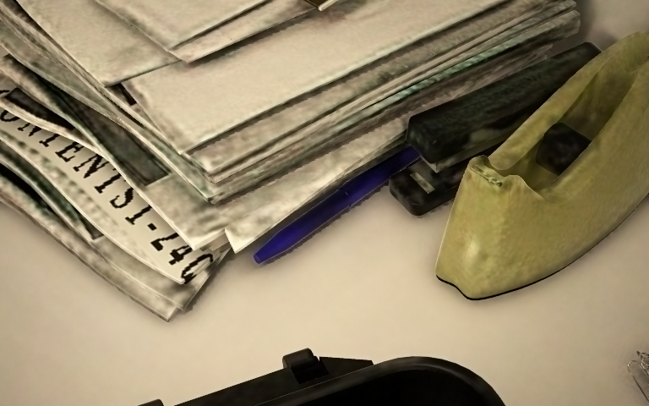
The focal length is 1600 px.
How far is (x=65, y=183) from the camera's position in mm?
923

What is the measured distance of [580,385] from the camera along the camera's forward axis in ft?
2.77

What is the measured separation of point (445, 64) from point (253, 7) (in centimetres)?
11.8

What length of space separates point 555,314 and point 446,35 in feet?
0.58

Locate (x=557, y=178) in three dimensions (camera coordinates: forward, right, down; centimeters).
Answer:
(89.0, 12.9, -1.4)

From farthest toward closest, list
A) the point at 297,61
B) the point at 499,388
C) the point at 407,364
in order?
the point at 297,61
the point at 499,388
the point at 407,364

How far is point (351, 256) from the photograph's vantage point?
2.989 feet

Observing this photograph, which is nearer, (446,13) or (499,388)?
(499,388)

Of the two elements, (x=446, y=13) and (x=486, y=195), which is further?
(x=446, y=13)

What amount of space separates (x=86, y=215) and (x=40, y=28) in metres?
0.11

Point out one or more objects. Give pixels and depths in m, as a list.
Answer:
- blue pen (327, 210): 0.921 m
- olive green tape dispenser (595, 114): 0.939 m

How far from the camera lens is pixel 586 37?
1.00 meters

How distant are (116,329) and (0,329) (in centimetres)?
6.3

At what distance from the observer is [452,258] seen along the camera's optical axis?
2.902ft

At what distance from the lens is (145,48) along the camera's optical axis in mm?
901

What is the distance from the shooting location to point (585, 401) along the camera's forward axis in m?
0.84

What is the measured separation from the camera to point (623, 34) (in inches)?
38.27

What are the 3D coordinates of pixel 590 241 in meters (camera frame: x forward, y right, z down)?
(0.908, 0.151, 0.022)
